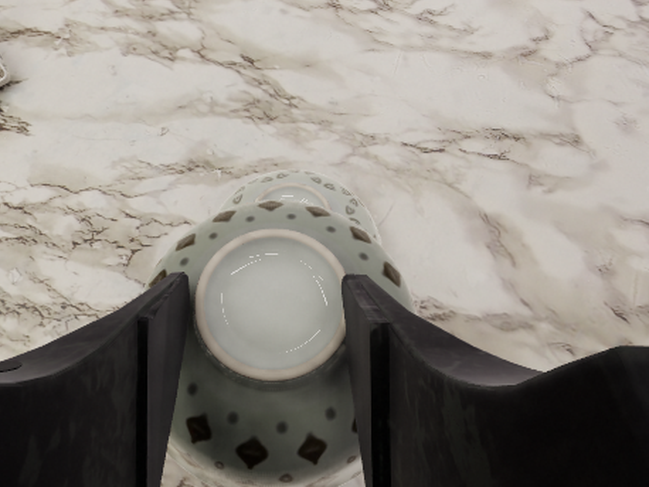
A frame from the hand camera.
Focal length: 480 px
Prompt: How far is pixel (109, 282) from me, looking through this camera? Round it. Tell me briefly.
Response: Looks like 30 centimeters.

Prompt: Compared with pixel (441, 438), is pixel (526, 247) closer to the camera? Write 1 for yes and 0 for no.
Response: 0

Prompt: Pixel (526, 247) from pixel (34, 472), distance? Round it. Answer in a sentence.
Response: It's about 31 centimeters.

Prompt: How far are pixel (445, 13) and pixel (376, 256) from each other? Round it. Tell me briefly.
Response: roughly 32 centimeters

Prompt: Give an estimate of the distance between pixel (441, 438) and pixel (193, 113). Round it. Tell me briefly.
Response: Estimated: 34 centimeters.

